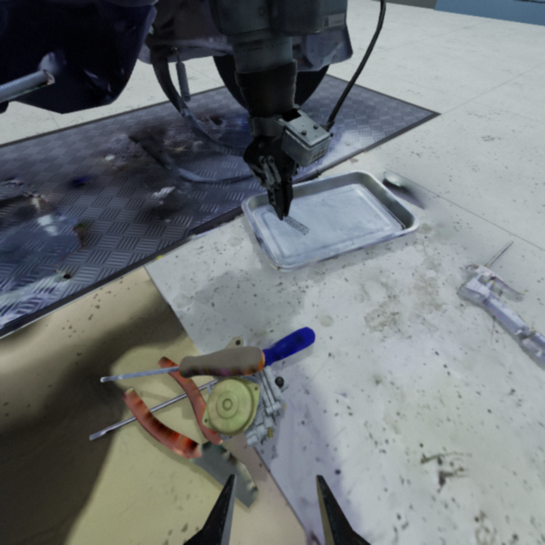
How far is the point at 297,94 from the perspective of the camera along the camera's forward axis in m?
0.745

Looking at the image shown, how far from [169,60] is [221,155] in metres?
0.229

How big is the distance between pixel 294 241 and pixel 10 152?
0.833 metres

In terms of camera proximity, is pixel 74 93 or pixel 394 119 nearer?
pixel 74 93

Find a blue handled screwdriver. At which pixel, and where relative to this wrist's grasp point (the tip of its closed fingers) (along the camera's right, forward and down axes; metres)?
(307, 335), offset (0.046, 0.216, -0.011)

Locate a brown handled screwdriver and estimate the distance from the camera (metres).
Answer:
[249, 362], 0.237 metres

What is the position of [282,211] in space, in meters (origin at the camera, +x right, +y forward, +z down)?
(0.016, 0.388, -0.097)

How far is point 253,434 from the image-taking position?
9.14 inches

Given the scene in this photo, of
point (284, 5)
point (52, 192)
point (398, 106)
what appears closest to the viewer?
point (284, 5)

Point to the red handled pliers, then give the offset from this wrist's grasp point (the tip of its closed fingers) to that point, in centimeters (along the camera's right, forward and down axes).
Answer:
(219, 457), offset (-5.9, 15.0, 10.4)

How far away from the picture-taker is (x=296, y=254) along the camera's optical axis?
0.449m

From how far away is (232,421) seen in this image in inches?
8.88

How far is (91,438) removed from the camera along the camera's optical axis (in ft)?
0.928

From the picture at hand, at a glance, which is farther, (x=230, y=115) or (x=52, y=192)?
(x=230, y=115)

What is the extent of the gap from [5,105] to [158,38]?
245 millimetres

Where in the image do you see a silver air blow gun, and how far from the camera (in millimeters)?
(484, 291), 380 millimeters

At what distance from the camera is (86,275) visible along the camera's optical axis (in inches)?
16.68

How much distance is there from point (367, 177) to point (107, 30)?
1.648ft

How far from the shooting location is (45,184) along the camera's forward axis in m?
0.582

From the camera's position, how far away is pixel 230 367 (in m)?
0.242

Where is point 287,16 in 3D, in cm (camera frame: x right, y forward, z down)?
(1.2, 20.2, -21.1)
